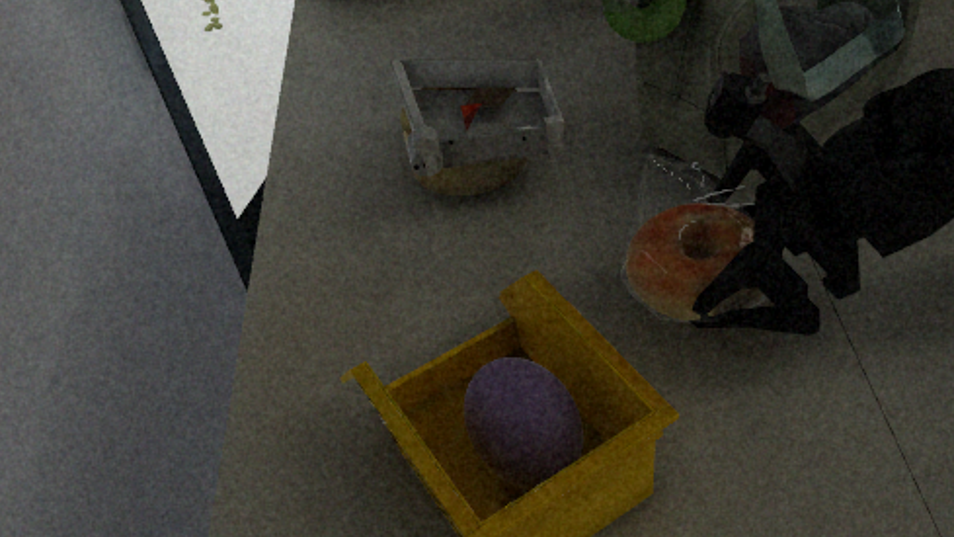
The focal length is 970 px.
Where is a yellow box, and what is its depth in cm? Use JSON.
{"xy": [599, 383], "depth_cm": 55.0}
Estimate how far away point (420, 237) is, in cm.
72.8
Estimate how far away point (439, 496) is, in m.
0.473
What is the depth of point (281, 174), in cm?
79.4
